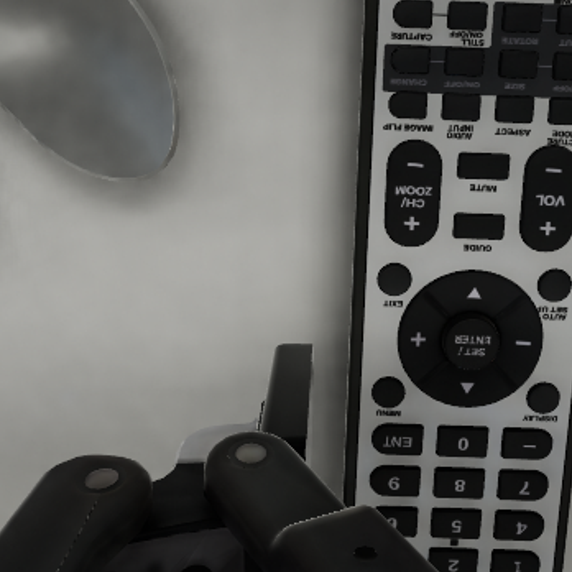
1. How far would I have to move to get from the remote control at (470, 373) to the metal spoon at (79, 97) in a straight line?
Looks like 101 mm.
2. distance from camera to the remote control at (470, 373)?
Around 183 mm.
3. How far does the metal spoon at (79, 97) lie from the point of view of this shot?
Somewhere near 182 mm.
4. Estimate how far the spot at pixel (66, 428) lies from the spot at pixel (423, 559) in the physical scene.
Best guess: 144 mm.
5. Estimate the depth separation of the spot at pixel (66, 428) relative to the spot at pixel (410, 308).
Roughly 39 mm.
